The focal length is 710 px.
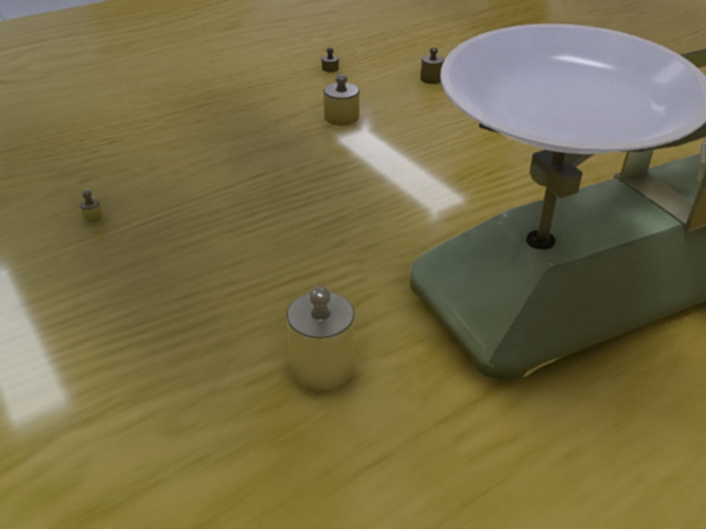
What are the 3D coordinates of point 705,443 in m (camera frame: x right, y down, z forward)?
(0.116, 0.059, 0.233)

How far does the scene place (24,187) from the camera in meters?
0.35

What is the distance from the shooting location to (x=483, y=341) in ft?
0.83

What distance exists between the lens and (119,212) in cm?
33.4

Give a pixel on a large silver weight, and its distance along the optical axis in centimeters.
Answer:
(314, 319), 23.9 centimeters

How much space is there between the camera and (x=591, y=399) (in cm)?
24.7

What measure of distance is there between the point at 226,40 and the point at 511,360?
1.133 ft

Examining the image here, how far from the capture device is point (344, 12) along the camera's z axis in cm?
54.1

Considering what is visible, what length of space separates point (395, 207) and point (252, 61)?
7.53 inches

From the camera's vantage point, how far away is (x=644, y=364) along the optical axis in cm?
26.0

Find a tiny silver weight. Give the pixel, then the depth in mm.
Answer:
(88, 208), 323 mm

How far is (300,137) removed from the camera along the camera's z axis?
0.39 meters

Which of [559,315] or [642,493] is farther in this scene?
[559,315]

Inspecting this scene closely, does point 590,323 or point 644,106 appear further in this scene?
point 590,323

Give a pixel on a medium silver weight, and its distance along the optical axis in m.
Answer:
[340,93], 0.394 m

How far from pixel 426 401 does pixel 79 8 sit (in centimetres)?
45.3

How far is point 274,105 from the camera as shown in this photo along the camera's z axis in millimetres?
420

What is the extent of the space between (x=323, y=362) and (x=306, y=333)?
0.01 meters

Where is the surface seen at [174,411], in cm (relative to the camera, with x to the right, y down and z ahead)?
(-6.1, 5.0, 24.2)

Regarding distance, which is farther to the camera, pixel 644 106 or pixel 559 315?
pixel 559 315
